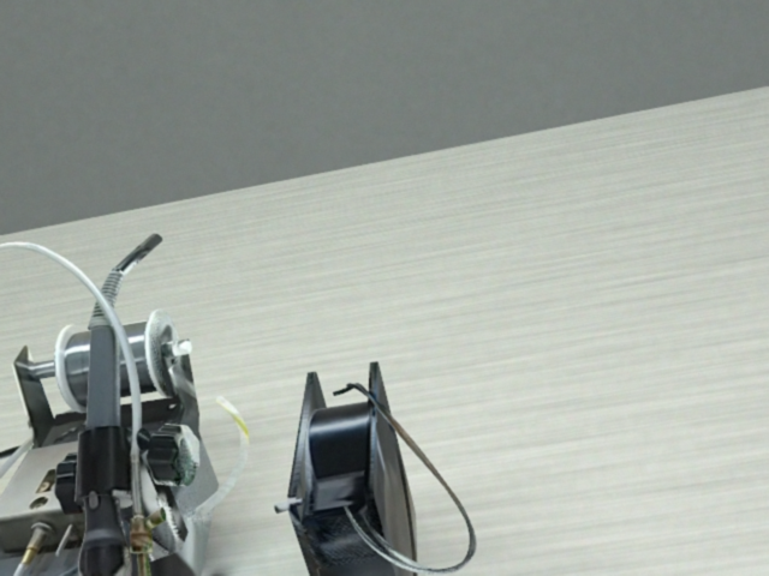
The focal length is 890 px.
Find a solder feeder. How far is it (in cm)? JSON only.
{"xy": [129, 491], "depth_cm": 40.4}
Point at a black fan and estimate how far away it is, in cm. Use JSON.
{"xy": [363, 474], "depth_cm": 40.8}
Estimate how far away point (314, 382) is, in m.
0.471
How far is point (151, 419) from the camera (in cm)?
57.5
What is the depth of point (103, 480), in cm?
39.7
